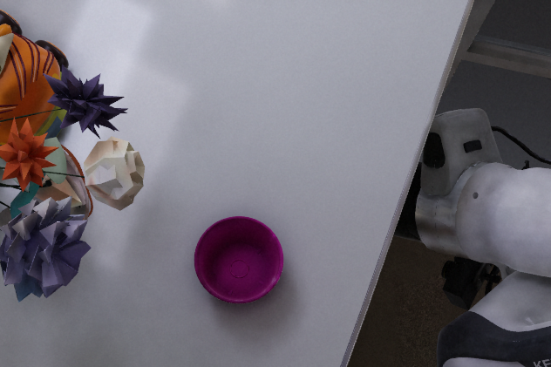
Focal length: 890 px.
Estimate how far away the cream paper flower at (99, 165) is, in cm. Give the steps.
Actual size ≈ 3.3 cm
Edges: (88, 188), (114, 137)
Size in the image = sqrt((114 - 88)^2 + (188 - 137)^2) = 57 px
Distance = focal length * actual size / size in the image = 890 * 3.3 / 57 = 51.5 cm
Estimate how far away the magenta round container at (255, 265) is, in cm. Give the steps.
Actual size ≈ 5.9 cm
Edges: (194, 260), (283, 260)
Size in the image = 283 - 194 = 89 px
Distance = focal length * actual size / size in the image = 890 * 5.9 / 89 = 59.0 cm
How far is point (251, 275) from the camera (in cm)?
62.4
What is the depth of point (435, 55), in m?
0.663
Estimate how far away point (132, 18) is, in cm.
67.4
